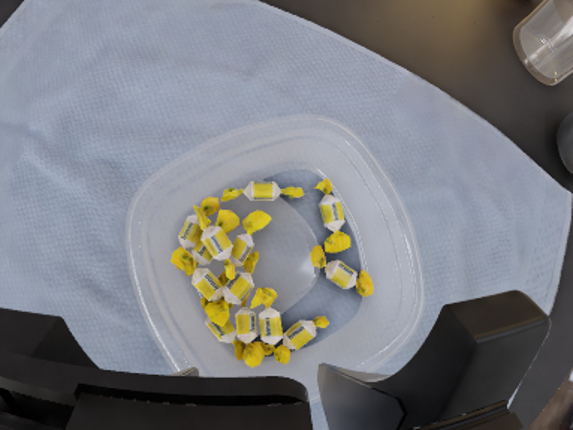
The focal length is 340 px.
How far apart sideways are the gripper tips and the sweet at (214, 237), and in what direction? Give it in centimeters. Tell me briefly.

Roughly 2.8 cm to the left for the sweet at (214, 237).

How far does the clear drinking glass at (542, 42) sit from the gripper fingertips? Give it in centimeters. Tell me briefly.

42.5 cm away.

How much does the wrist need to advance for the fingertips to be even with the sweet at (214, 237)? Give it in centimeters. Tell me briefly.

9.4 cm forward.

